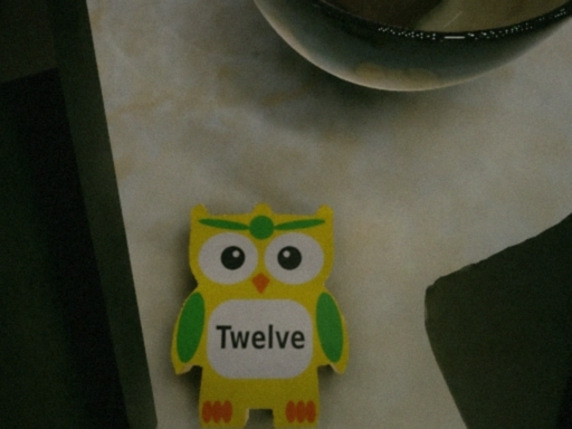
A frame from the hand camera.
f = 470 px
Q1. Of the yellow owl block @ (275, 342) and pixel (226, 8), which lies nearer to the camera?
A1. the yellow owl block @ (275, 342)

Q2. Of pixel (401, 32) and pixel (257, 156), which lies nearer to the camera?
A2. pixel (401, 32)

Q3. Of pixel (565, 0) and pixel (229, 30), which lies nearer to the camera?
A3. pixel (565, 0)

Q4. Any idea how far the yellow owl block @ (275, 342) is from pixel (226, 8), in cm?
A4. 14.1 centimeters

